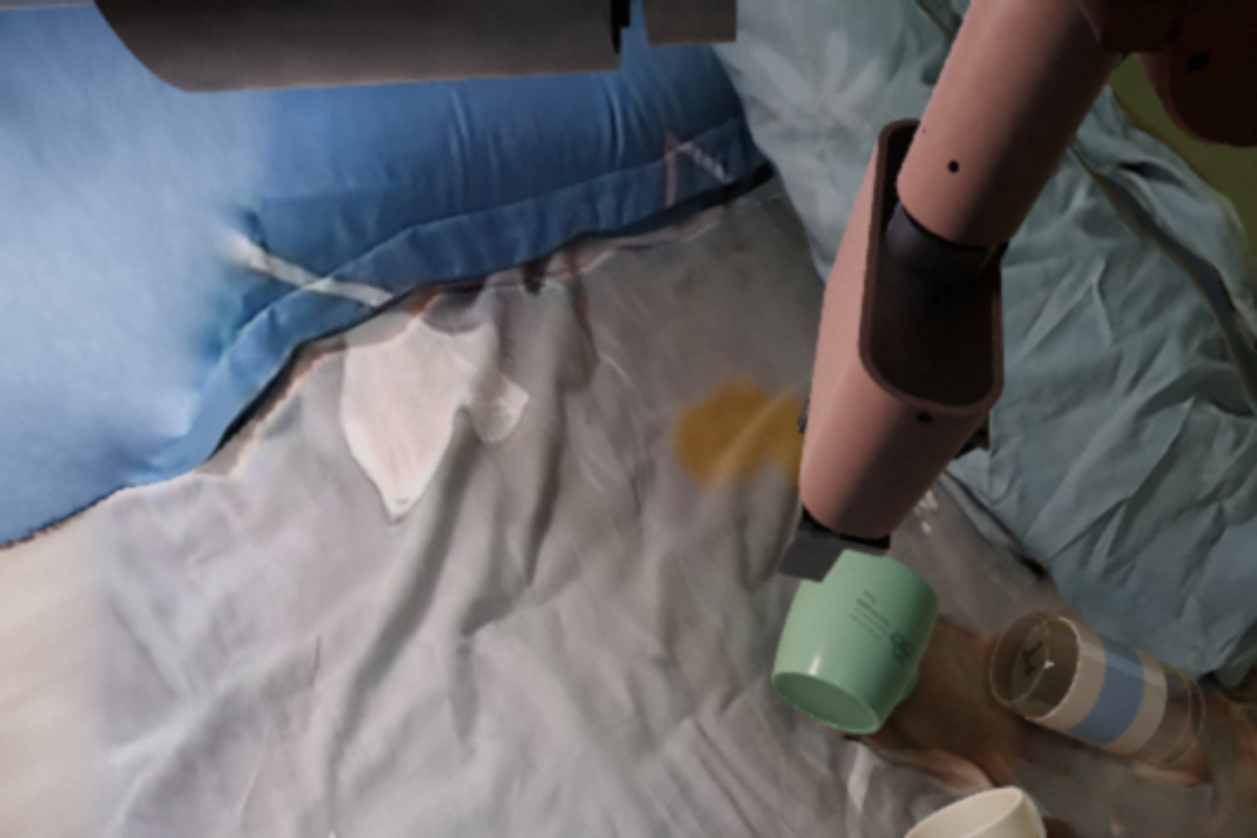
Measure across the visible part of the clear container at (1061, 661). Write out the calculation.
Actual size ≈ 7.2 cm
Edges: (1078, 738), (1116, 641)
Apparent size = sqrt((1116 - 1078)^2 + (738 - 641)^2) = 104 px
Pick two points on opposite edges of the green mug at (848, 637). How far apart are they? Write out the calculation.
Actual size ≈ 8.5 cm
Edges: (787, 617), (918, 661)
Apparent size = sqrt((918 - 787)^2 + (661 - 617)^2) = 138 px
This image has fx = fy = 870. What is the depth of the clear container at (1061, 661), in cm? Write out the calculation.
Distance from the camera = focal length * actual size / apparent size = 870 * 7.2 / 104 = 60.2 cm
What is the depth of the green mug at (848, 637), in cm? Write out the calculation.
Distance from the camera = focal length * actual size / apparent size = 870 * 8.5 / 138 = 53.6 cm
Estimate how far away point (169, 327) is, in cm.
44.5
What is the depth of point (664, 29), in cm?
17.2
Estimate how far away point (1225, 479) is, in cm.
68.9
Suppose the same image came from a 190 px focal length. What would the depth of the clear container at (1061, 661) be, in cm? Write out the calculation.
Distance from the camera = focal length * actual size / apparent size = 190 * 7.2 / 104 = 13.2 cm
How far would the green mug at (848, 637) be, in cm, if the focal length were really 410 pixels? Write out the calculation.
Distance from the camera = focal length * actual size / apparent size = 410 * 8.5 / 138 = 25.3 cm
